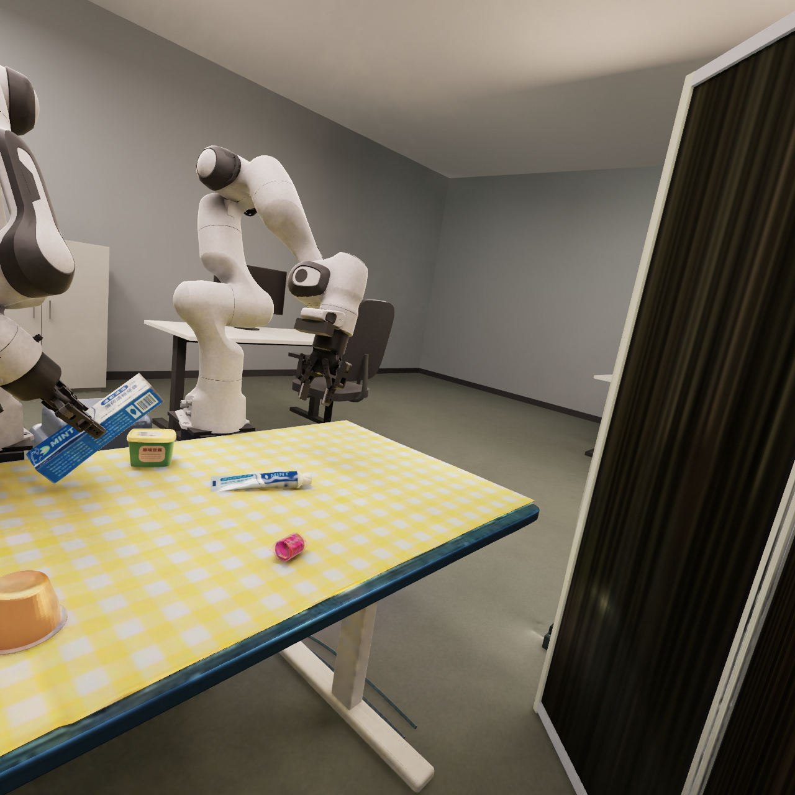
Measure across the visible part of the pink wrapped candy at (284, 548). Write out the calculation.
Physical span ≈ 5.0 cm
Endpoints: (275, 555), (303, 537)
Span in the image = √((303 - 275)² + (555 - 537)²) = 33 px
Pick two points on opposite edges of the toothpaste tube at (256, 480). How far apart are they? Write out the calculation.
Physical span ≈ 18.1 cm
Endpoints: (210, 483), (303, 478)
Span in the image = √((303 - 210)² + (483 - 478)²) = 93 px
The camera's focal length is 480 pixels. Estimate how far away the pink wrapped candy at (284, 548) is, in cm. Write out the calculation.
Distance from the camera = focal length · physical span / span in the image = 480 · 5.0 / 33 = 72.7 cm
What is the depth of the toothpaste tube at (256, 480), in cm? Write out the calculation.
Distance from the camera = focal length · physical span / span in the image = 480 · 18.1 / 93 = 93.4 cm
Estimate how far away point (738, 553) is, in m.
0.841
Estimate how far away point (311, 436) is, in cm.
135.9
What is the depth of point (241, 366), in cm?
129.0
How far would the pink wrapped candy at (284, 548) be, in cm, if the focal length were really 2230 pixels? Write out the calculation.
Distance from the camera = focal length · physical span / span in the image = 2230 · 5.0 / 33 = 337.9 cm
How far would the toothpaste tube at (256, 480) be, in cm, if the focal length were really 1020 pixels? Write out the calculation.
Distance from the camera = focal length · physical span / span in the image = 1020 · 18.1 / 93 = 198.5 cm
